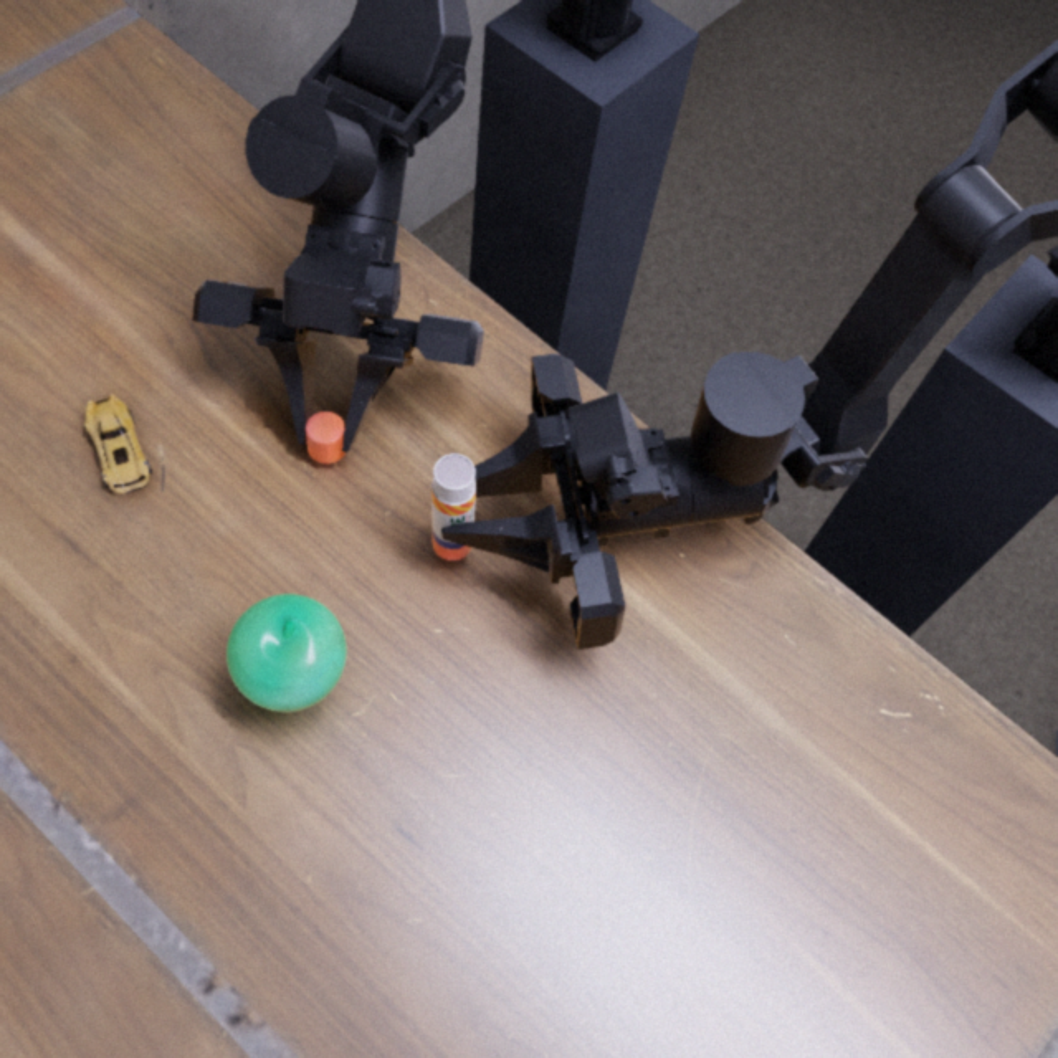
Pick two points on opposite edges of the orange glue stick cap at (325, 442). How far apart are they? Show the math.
Real size ≈ 3.5 cm
Opposite edges: (325, 412), (325, 462)
Size in the image = 462 − 412 = 50 px
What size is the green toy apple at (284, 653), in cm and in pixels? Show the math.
Real size ≈ 6.8 cm
Opposite edges: (244, 694), (328, 610)
Size in the image = √((328 − 244)² + (694 − 610)²) = 119 px
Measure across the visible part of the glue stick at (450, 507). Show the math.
Real size ≈ 2.6 cm
Opposite edges: (431, 507), (474, 507)
Size in the image = 474 − 431 = 43 px
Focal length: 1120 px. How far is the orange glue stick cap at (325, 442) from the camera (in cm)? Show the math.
Distance from the camera = focal length × real size / size in the image = 1120 × 3.5 / 50 = 78.4 cm
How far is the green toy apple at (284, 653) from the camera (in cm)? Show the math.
Distance from the camera = focal length × real size / size in the image = 1120 × 6.8 / 119 = 64.0 cm
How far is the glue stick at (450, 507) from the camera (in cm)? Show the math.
Distance from the camera = focal length × real size / size in the image = 1120 × 2.6 / 43 = 67.7 cm
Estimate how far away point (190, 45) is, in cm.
134.9
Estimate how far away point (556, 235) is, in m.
1.15
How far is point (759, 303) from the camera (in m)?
2.01
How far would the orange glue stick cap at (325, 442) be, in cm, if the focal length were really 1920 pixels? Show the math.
Distance from the camera = focal length × real size / size in the image = 1920 × 3.5 / 50 = 134.4 cm
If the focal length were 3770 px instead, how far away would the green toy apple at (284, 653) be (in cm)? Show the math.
Distance from the camera = focal length × real size / size in the image = 3770 × 6.8 / 119 = 215.4 cm
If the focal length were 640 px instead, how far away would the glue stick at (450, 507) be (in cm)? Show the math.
Distance from the camera = focal length × real size / size in the image = 640 × 2.6 / 43 = 38.7 cm
